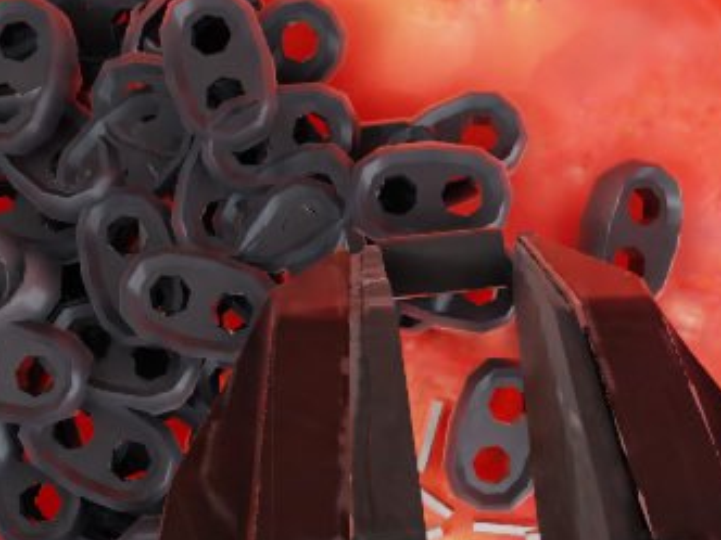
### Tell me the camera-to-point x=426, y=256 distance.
10.5cm

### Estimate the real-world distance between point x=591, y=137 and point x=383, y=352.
7.1cm

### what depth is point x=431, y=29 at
13.4cm

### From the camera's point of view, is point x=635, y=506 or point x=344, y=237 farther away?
point x=344, y=237

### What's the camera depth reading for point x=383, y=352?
7.4cm

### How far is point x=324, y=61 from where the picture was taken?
13.0cm

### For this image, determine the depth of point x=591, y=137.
13.3cm

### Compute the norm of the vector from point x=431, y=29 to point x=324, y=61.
1.7cm

